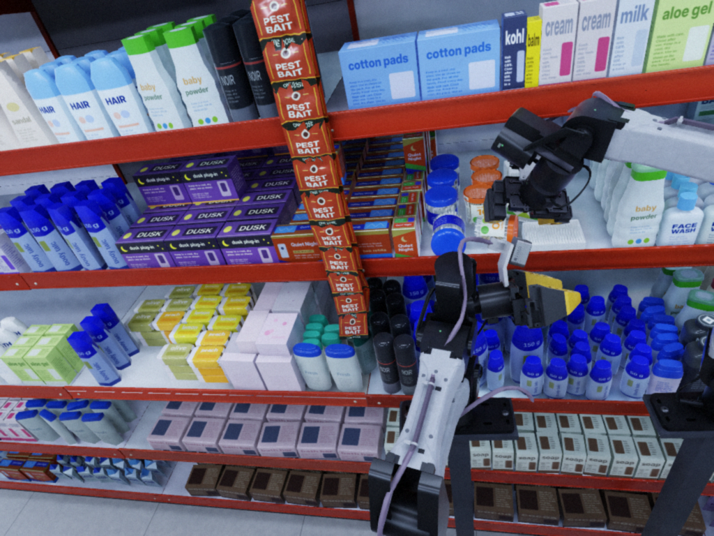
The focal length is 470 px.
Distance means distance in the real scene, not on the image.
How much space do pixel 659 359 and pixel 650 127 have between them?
1.932 ft

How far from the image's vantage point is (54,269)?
1.21 m

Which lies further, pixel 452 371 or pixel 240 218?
pixel 240 218

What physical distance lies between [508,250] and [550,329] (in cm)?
45.1

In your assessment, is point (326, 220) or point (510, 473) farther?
point (510, 473)

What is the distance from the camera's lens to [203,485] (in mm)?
1640

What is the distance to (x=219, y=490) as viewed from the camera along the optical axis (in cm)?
162.8

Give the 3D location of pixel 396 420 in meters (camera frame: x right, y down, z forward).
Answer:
(0.112, 0.432, 1.324)

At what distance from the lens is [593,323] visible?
112.8cm

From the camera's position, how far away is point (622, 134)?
595 millimetres

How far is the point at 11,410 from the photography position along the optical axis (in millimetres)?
1585

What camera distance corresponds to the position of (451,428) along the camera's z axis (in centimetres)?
70.5

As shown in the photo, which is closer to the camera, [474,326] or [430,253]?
[474,326]

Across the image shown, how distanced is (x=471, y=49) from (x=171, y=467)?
5.819 ft

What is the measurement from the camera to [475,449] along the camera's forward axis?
121.6 centimetres

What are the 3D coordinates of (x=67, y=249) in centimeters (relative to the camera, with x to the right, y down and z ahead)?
(-72.0, -4.6, 116.2)

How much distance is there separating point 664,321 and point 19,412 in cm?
188.1
